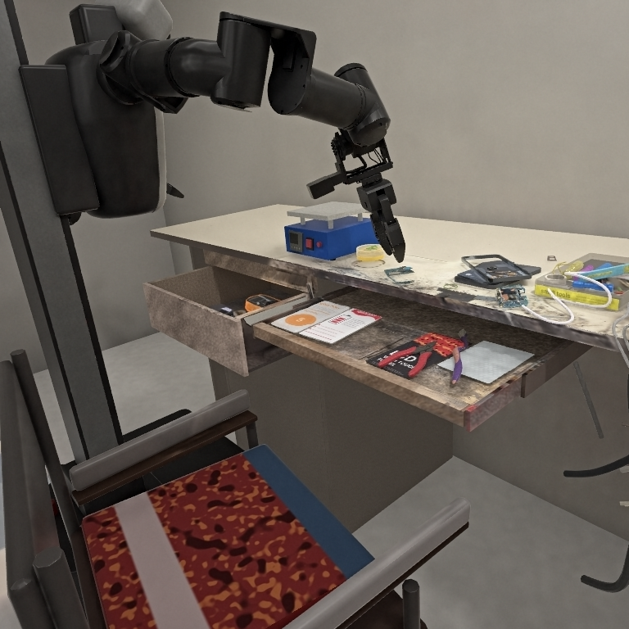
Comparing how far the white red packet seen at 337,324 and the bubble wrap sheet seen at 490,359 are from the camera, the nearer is the bubble wrap sheet.
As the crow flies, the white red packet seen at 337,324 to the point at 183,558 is 51.5 cm.
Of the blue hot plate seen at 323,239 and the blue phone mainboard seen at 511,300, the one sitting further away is the blue hot plate.
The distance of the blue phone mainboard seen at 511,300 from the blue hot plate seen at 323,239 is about 48.2 cm.
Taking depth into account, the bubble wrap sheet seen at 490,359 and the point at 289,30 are 59.8 cm apart.
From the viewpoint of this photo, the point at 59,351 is 111.9 cm away.
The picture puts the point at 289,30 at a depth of 71.1 cm.
